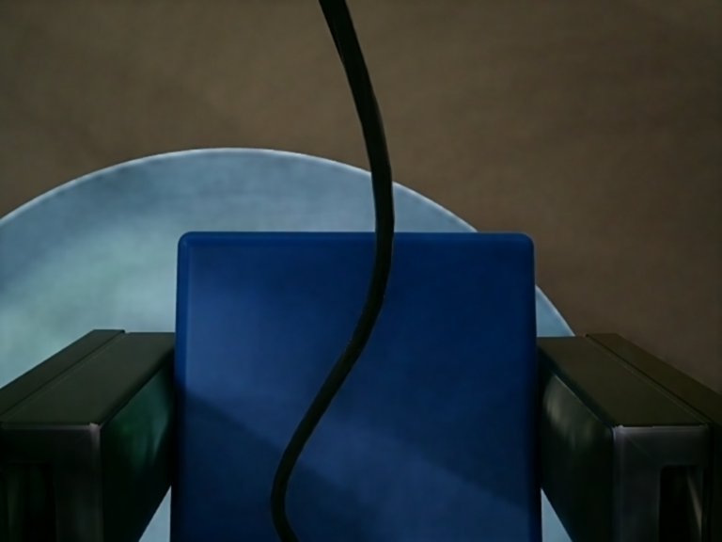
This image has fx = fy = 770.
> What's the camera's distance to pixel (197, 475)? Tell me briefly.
10.0 centimeters or so.
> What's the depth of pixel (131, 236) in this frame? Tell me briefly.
Estimated at 19.4 centimeters.
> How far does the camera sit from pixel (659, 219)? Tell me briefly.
Depth: 25.6 centimeters.
